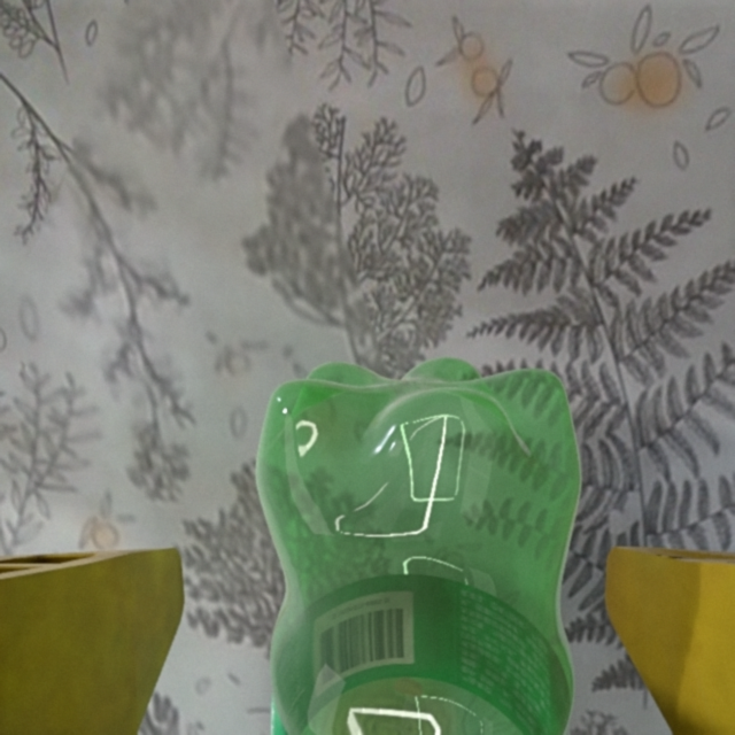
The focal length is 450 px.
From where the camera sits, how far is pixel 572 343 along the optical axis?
4.76 inches

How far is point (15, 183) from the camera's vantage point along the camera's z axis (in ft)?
0.39

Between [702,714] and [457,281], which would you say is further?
[457,281]

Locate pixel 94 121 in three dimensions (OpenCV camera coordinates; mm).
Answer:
(-71, -64, 118)

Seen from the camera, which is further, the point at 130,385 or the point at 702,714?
the point at 130,385

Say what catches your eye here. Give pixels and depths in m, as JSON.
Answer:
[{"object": "green plastic bottle", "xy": [389, 592], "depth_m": 0.064}]

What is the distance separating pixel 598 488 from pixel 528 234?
0.07 meters

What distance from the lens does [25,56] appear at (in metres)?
0.12

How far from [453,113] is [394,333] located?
58 millimetres

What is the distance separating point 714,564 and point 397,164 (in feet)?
0.34

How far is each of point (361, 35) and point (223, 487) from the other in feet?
0.41

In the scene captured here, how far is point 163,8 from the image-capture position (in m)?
0.11

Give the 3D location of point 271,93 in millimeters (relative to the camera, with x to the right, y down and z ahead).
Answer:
(-25, -71, 116)

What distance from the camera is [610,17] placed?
4.42 inches

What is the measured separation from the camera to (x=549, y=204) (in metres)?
0.12

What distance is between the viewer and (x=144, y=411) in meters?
0.12

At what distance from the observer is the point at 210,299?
0.399 feet

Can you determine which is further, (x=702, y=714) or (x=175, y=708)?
(x=175, y=708)
